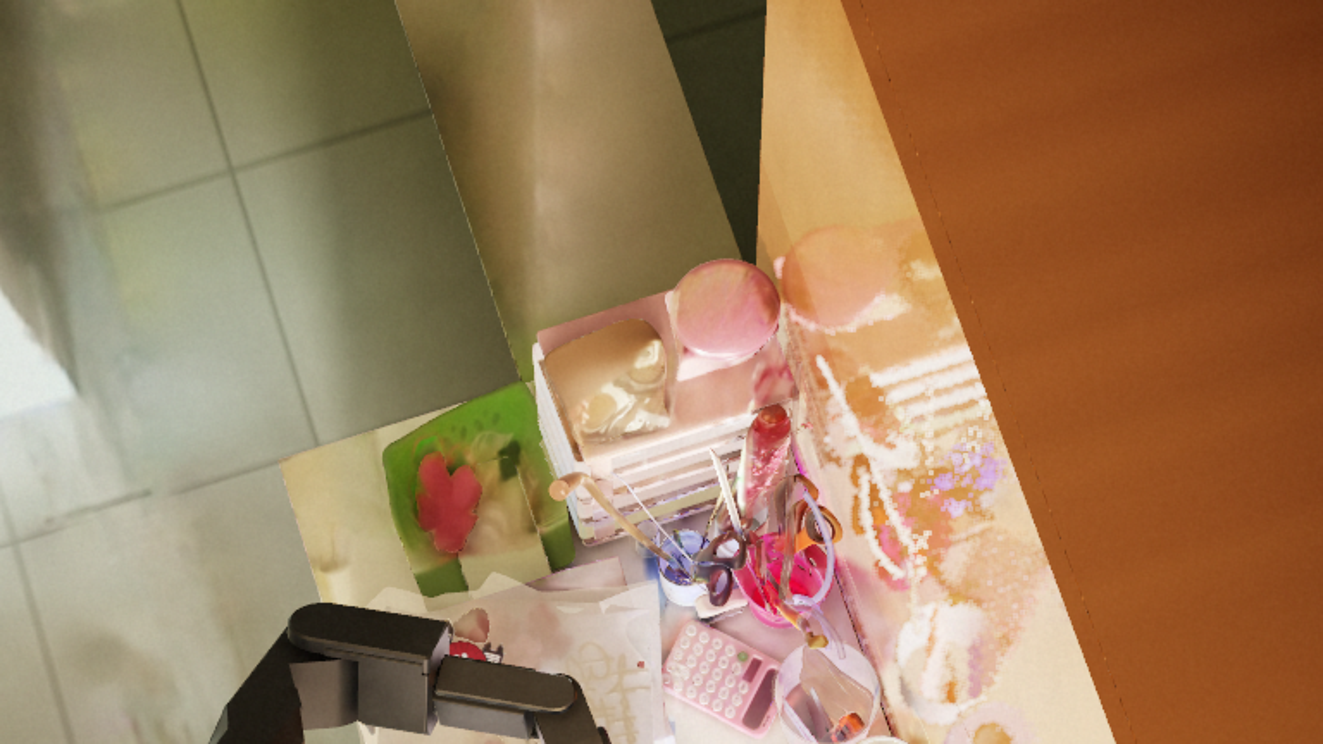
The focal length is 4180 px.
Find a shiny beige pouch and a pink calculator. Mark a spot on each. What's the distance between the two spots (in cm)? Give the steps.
Shiny beige pouch: at (624, 355), depth ≈ 448.6 cm
Pink calculator: at (689, 667), depth ≈ 471.3 cm
Gap in the image plane ≈ 35.8 cm
Depth gap = 471.3 - 448.6 = 22.7 cm
Straight-line distance = √(gap in the image plane² + depth gap²) = √(35.8² + 22.7²) = 42.4 cm
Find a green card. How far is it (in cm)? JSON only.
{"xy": [436, 484], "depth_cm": 472.5}
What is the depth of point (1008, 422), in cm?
344.3
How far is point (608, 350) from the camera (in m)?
4.494
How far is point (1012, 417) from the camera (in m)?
3.445
